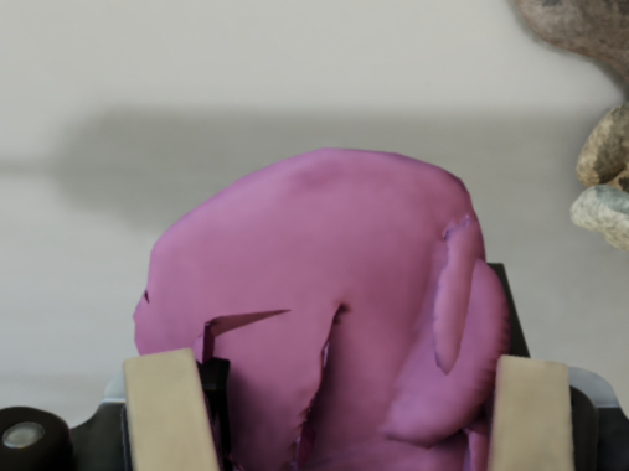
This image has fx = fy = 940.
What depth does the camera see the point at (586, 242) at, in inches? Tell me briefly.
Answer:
In this image, the depth of the point at (586, 242) is roughly 15.0in.
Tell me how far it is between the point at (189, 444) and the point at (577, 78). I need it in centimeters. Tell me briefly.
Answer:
Measured point to point, the point at (189, 444) and the point at (577, 78) are 27.4cm apart.
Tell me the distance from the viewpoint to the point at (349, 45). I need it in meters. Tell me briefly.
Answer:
From the lens, the point at (349, 45) is about 0.344m away.
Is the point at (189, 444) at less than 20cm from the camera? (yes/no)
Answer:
yes
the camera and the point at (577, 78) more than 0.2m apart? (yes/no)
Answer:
yes
